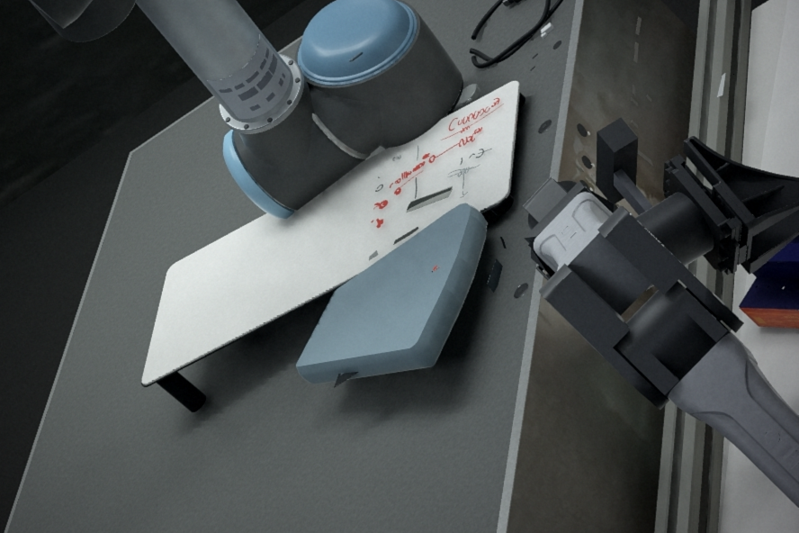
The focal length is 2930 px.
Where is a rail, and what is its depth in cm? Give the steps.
Location: (714, 23)
Endpoints: (694, 59), (747, 63)
Apparent span = √((747 - 694)² + (63 - 59)²) = 53 px
True span ≈ 5.5 cm
Depth = focal length × true span / apparent span = 2930 × 5.5 / 53 = 304.1 cm
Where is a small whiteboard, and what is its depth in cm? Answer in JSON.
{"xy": [222, 272], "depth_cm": 304.3}
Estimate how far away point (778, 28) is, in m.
3.08
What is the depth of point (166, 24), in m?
2.82
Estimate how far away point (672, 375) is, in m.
2.14
